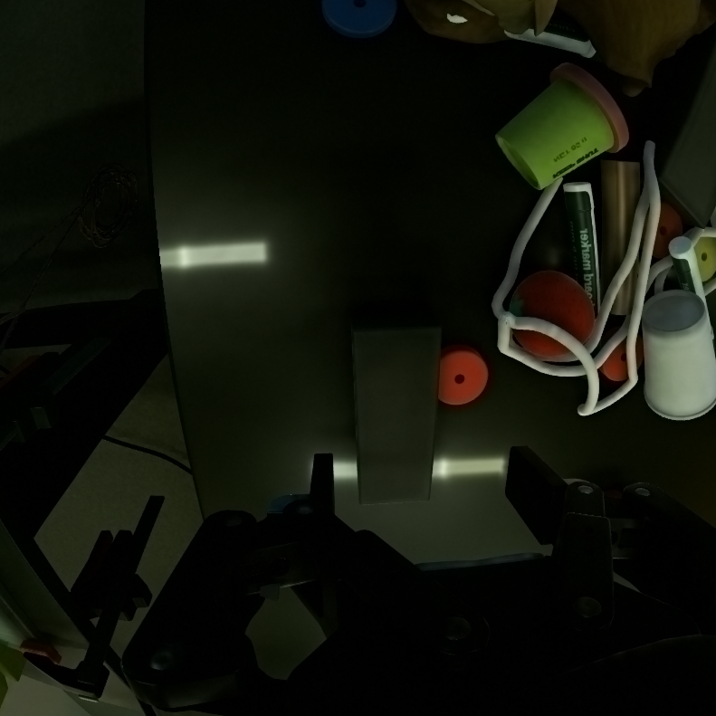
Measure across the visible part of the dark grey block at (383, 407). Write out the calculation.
Physical size ~ 4.7 cm
Opposite edges: (354, 409), (437, 406)
Apparent size = sqrt((437 - 354)**2 + (409 - 406)**2) = 83 px
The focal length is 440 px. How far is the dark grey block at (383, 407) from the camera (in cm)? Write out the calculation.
Distance = focal length * physical size / apparent size = 440 * 4.7 / 83 = 24.9 cm
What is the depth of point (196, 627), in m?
0.070
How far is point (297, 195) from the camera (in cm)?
21.3
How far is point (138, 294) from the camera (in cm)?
83.3
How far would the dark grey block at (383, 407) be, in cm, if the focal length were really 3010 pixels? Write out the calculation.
Distance = focal length * physical size / apparent size = 3010 * 4.7 / 83 = 170.4 cm
